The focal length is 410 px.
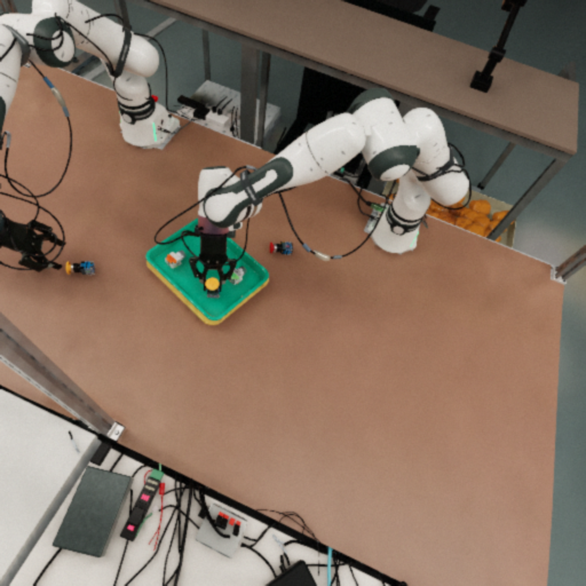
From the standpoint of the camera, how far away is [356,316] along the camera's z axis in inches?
52.49

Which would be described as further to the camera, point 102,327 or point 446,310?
point 446,310

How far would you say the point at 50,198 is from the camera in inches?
55.53

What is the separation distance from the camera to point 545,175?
178.3 cm

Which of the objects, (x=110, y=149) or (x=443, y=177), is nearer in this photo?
(x=443, y=177)

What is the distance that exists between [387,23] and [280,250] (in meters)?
1.38

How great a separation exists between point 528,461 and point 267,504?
0.75 m

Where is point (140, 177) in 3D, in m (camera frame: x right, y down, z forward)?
(-0.566, -0.426, 1.510)

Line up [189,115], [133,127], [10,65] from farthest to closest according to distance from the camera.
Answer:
[189,115] → [133,127] → [10,65]

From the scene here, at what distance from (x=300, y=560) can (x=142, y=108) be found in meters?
1.49

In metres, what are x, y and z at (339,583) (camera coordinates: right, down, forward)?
(0.108, 0.679, 0.954)

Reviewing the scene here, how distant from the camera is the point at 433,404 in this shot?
3.988 ft

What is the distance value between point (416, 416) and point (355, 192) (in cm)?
87.5

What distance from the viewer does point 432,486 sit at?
1098mm

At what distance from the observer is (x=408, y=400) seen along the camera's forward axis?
47.73 inches

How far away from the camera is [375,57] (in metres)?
1.80

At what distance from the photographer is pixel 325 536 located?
1.01 metres
